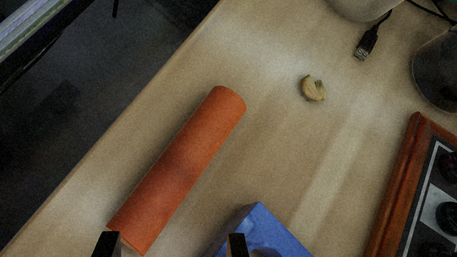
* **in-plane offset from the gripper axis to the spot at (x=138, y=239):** Left by 3 cm and down by 6 cm
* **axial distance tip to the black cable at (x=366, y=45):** 29 cm
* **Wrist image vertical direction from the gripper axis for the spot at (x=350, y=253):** Down
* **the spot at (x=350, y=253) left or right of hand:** Right
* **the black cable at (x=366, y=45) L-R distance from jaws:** Right by 20 cm
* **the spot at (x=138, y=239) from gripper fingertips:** 14 cm
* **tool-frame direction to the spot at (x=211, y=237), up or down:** Down
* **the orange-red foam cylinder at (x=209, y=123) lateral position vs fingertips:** Right by 2 cm
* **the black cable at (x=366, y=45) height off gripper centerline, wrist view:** Up by 7 cm
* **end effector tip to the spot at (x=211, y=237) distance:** 19 cm
